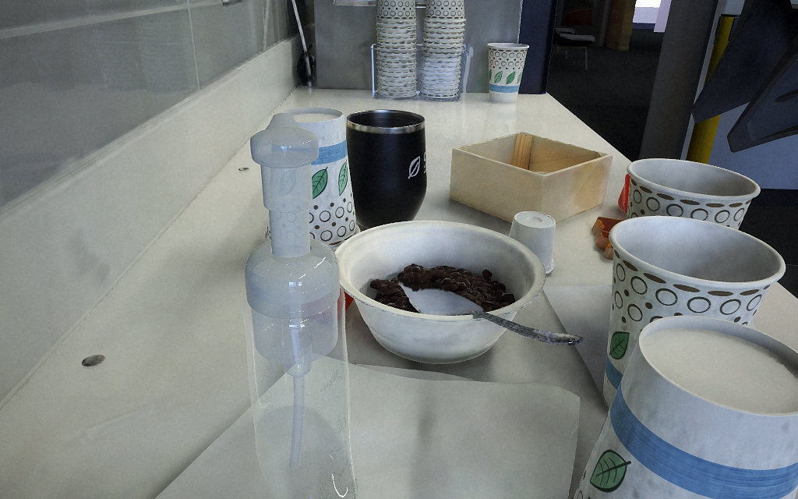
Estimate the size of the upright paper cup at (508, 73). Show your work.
Actual size ≈ 13.5 cm
Opposite edges: (508, 43), (508, 102)
Apparent size = 102 − 43 = 59 px
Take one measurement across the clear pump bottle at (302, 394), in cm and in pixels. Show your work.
Actual size ≈ 4.7 cm
Opposite edges: (251, 398), (349, 392)
Apparent size = √((349 − 251)² + (398 − 392)²) = 98 px
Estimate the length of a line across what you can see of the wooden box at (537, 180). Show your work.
Actual size ≈ 18.6 cm
Opposite edges: (451, 164), (605, 194)
Apparent size = √((605 − 451)² + (194 − 164)²) = 157 px
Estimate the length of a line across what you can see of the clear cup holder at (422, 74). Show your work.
Actual size ≈ 19.3 cm
Opposite edges: (371, 71), (462, 73)
Apparent size = √((462 − 371)² + (73 − 71)²) = 91 px
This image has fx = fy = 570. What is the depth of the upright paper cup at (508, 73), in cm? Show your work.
Depth = focal length × actual size ÷ apparent size = 570 × 13.5 ÷ 59 = 130.4 cm
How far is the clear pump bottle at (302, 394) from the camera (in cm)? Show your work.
Depth = focal length × actual size ÷ apparent size = 570 × 4.7 ÷ 98 = 27.3 cm
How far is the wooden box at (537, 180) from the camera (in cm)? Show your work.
Depth = focal length × actual size ÷ apparent size = 570 × 18.6 ÷ 157 = 67.5 cm
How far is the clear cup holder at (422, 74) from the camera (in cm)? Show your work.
Depth = focal length × actual size ÷ apparent size = 570 × 19.3 ÷ 91 = 120.9 cm
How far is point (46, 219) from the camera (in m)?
0.40
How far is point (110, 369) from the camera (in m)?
0.39
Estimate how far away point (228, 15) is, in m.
0.85
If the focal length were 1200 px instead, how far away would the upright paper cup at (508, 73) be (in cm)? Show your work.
Depth = focal length × actual size ÷ apparent size = 1200 × 13.5 ÷ 59 = 274.6 cm
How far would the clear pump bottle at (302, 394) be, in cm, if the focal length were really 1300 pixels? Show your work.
Depth = focal length × actual size ÷ apparent size = 1300 × 4.7 ÷ 98 = 62.3 cm
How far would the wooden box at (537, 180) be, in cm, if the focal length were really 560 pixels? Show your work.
Depth = focal length × actual size ÷ apparent size = 560 × 18.6 ÷ 157 = 66.3 cm
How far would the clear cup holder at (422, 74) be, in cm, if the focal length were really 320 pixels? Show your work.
Depth = focal length × actual size ÷ apparent size = 320 × 19.3 ÷ 91 = 67.9 cm
